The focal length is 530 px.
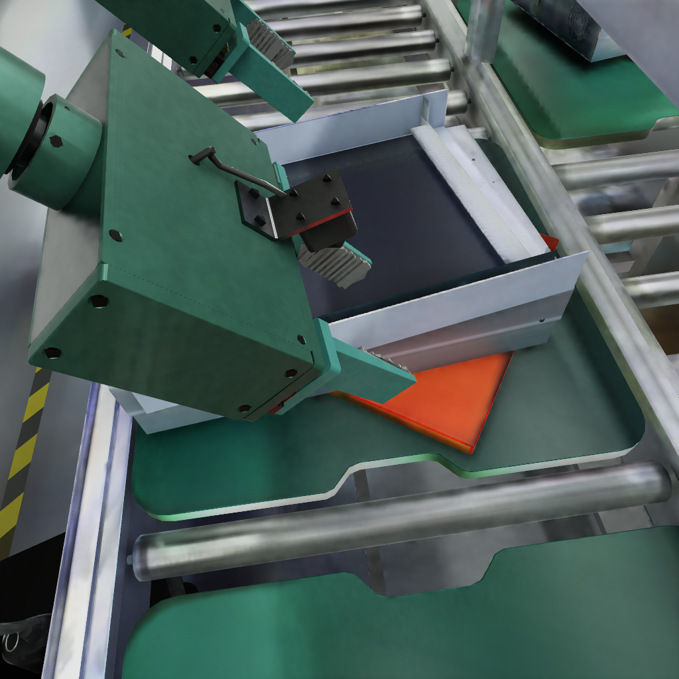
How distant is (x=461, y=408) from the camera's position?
0.491m

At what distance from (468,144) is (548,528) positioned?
36.45 inches

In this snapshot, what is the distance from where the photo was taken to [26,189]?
17.7cm

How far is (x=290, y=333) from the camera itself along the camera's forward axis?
0.193m

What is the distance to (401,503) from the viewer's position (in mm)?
478

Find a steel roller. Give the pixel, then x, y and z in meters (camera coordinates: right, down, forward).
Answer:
(544, 506), at (0.183, 0.149, 0.473)

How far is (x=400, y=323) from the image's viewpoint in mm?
419

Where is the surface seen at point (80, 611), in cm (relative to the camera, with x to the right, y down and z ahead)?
(-20.6, 21.6, 42.2)

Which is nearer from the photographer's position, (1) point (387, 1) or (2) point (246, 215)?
(2) point (246, 215)

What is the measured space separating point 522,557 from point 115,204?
0.406 meters

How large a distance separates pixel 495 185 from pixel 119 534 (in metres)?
0.485

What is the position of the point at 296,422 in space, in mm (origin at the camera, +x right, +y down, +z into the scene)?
(-41, 80, 510)

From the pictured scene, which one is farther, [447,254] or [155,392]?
[447,254]

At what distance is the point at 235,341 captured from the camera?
17.2 centimetres

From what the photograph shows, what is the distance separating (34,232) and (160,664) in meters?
1.840

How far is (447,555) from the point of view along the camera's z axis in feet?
3.794

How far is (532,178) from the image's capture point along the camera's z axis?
2.292 feet
